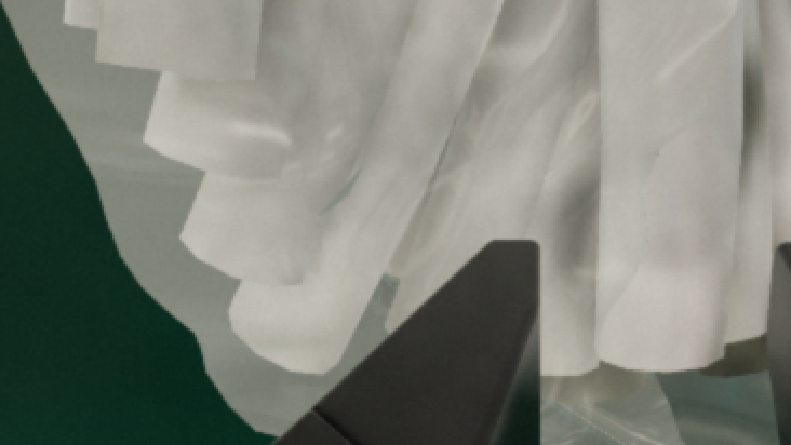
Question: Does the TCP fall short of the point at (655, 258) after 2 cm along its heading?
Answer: no

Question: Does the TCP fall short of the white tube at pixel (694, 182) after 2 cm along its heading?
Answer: no

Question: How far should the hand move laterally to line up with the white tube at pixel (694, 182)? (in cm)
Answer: right by 0.4

